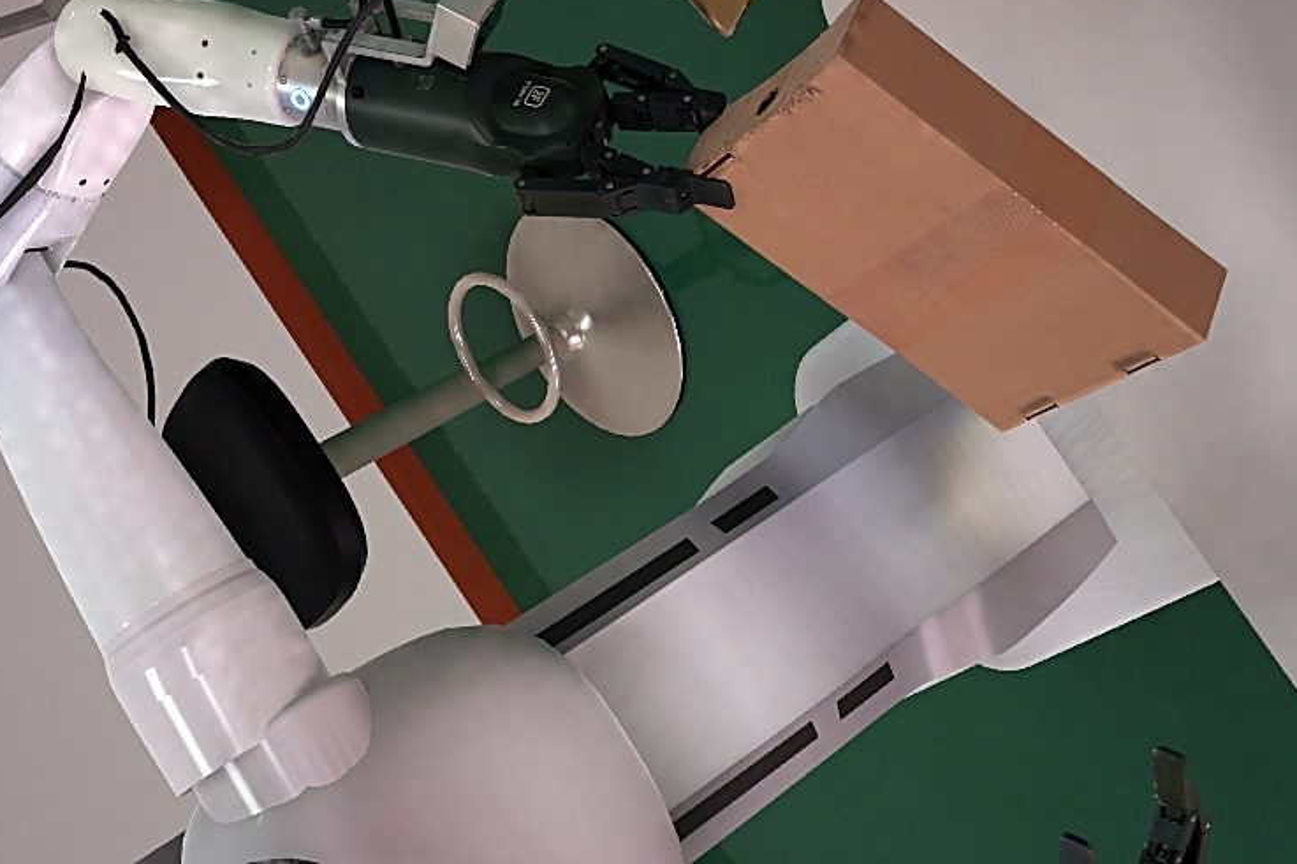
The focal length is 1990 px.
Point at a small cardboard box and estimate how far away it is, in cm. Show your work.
Location: (1005, 248)
Opposite edges: (762, 82), (1133, 372)
Apparent size = √((1133 - 762)² + (372 - 82)²) = 471 px
Real size ≈ 25.2 cm
Distance = focal length × real size / apparent size = 1990 × 25.2 / 471 = 106.5 cm
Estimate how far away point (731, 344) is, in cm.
281.5
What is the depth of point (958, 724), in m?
2.788
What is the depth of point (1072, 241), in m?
1.008
